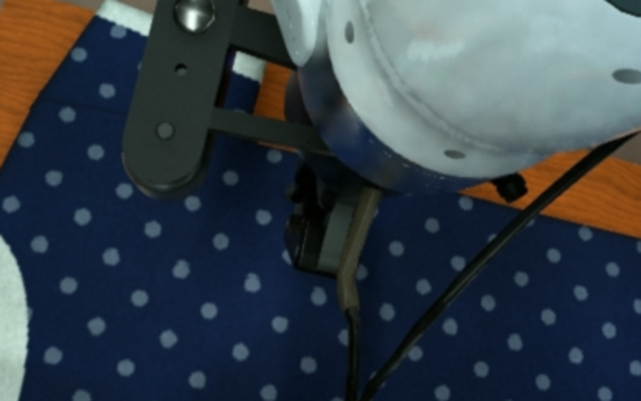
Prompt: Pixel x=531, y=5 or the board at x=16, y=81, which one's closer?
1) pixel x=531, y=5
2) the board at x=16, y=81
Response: 1)

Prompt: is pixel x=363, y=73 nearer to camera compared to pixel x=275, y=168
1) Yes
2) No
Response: 1)

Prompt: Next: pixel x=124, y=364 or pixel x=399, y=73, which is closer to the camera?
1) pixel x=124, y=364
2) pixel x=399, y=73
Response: 2)

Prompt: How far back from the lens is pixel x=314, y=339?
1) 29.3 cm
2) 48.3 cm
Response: 2)

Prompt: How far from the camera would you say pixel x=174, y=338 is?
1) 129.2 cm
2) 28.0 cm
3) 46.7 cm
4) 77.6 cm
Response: 3)

